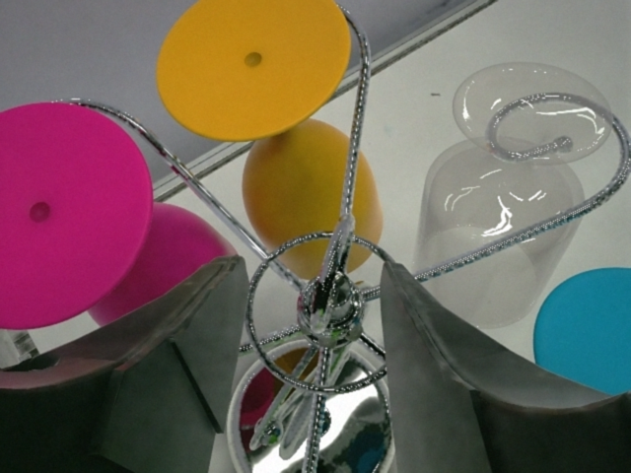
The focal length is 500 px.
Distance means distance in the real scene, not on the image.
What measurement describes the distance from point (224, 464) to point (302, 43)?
38.0cm

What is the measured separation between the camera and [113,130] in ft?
0.547

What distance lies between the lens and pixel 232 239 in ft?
1.774

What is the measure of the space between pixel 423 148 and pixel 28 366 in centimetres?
56.6

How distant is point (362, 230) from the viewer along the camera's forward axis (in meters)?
0.290

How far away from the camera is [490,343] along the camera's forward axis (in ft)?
0.290

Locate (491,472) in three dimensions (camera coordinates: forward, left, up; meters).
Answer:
(0.056, -0.020, -0.026)

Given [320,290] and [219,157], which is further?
[219,157]

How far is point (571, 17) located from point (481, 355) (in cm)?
77.9

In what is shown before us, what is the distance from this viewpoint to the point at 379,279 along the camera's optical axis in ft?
1.720

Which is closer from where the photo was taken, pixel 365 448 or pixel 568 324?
pixel 568 324

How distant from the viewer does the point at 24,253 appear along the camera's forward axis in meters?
0.160

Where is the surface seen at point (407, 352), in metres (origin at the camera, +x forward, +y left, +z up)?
(0.105, -0.019, -0.024)

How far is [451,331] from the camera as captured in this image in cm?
9.4

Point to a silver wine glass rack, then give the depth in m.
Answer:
(314, 422), 0.155 m

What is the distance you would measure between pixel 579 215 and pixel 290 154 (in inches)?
5.01

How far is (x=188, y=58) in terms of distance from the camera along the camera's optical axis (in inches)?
7.72
